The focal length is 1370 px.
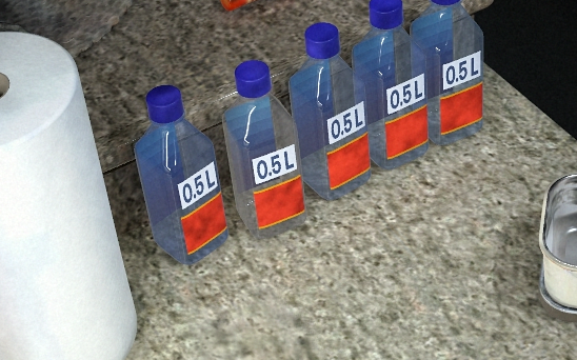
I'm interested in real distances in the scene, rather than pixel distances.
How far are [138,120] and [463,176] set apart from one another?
0.319 metres

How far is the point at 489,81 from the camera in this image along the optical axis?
1.422 metres

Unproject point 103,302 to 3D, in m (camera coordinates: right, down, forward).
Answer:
(-0.153, 0.101, 1.131)

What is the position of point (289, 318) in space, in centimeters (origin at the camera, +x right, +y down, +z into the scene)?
(0.0, 12.2, 120.8)

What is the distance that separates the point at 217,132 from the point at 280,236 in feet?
0.378

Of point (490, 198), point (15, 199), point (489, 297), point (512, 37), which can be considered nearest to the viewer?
point (15, 199)

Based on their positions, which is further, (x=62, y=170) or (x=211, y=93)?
(x=211, y=93)

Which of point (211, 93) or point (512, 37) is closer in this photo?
point (211, 93)

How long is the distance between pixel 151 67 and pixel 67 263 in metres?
0.288

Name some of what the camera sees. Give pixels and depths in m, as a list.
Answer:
- blue water bottle (191, 204): 1.218 m

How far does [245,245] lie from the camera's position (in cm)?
127.9

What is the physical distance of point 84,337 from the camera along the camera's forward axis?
1.130 metres

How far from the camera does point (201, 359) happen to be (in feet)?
3.879

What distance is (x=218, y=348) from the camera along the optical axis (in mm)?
1189

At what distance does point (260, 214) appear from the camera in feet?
4.115

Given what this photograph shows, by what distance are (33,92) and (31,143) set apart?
5.1 cm

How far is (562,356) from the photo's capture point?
1.149 meters

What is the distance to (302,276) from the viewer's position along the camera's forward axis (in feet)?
4.079
